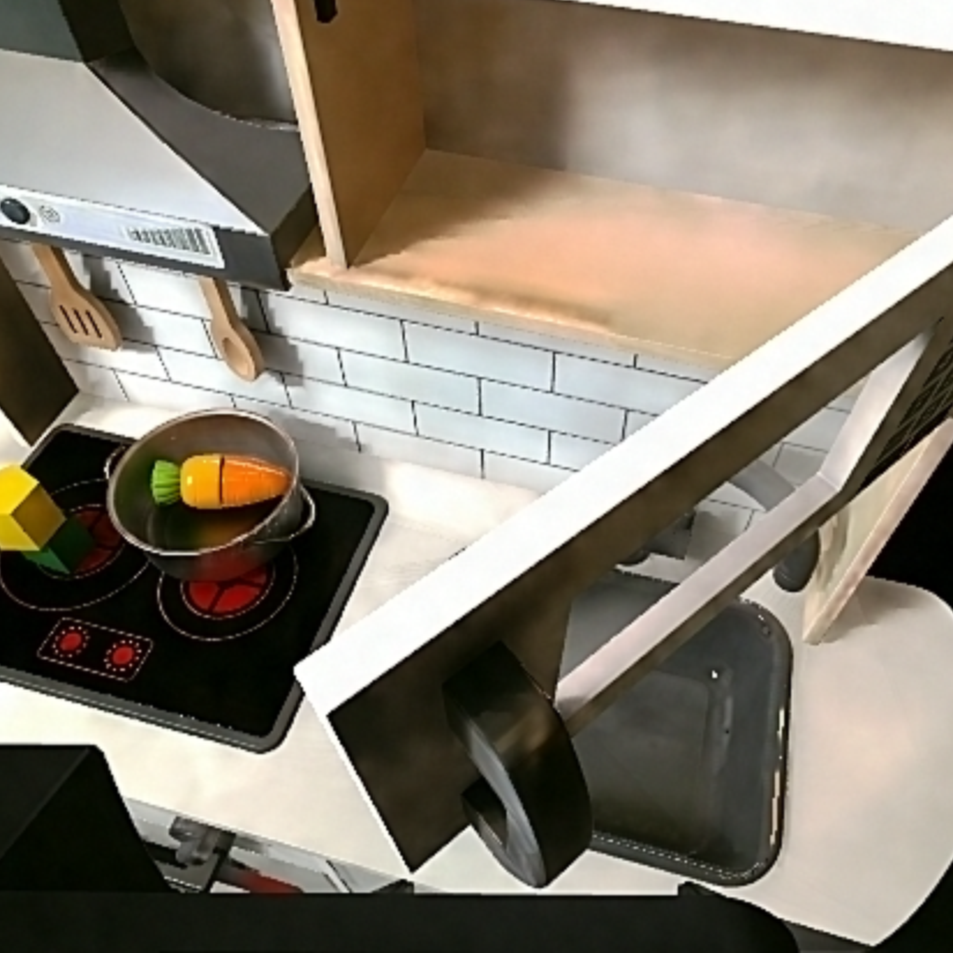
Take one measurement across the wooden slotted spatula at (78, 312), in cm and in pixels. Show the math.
Actual size ≈ 7.9 cm
Opposite edges: (32, 252), (106, 348)
Apparent size = √((106 − 32)² + (348 − 252)²) = 121 px
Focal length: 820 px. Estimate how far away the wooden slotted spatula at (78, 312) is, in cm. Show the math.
Distance = focal length × actual size / apparent size = 820 × 7.9 / 121 = 53.5 cm
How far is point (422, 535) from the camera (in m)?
0.58
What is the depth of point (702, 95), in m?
0.36
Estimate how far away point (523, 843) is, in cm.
15.2
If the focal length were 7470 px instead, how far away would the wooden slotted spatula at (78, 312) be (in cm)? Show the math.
Distance = focal length × actual size / apparent size = 7470 × 7.9 / 121 = 487.7 cm
